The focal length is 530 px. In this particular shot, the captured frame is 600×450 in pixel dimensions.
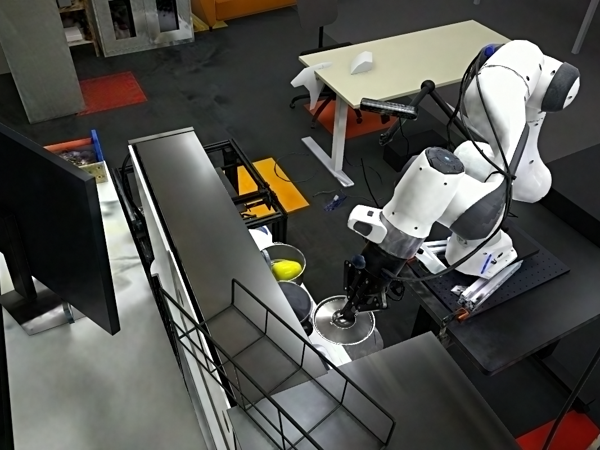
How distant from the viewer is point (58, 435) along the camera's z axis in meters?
1.007

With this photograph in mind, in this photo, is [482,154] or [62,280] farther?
[62,280]

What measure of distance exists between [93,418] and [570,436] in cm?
224.5

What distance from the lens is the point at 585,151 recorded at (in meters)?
2.064

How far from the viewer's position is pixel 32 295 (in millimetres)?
1225

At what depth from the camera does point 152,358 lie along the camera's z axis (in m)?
1.137

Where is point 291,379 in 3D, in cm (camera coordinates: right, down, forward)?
(-1.1, 18.6, 64.2)

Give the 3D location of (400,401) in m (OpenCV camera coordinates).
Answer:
(0.117, 0.206, 0.625)

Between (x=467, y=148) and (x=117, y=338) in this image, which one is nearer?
(x=117, y=338)

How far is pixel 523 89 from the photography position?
99.5cm

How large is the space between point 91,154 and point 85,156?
19mm

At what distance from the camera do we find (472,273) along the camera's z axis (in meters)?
1.598

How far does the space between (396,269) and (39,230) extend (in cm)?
70.7

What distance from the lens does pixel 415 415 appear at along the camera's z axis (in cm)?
61.2

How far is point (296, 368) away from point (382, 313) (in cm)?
236.0

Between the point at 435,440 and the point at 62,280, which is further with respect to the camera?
the point at 62,280

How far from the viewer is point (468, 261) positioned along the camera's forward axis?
158.2cm

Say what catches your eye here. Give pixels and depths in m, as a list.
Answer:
- large screen [44, 198]: 0.979 m
- wire basket [278, 406]: 0.496 m
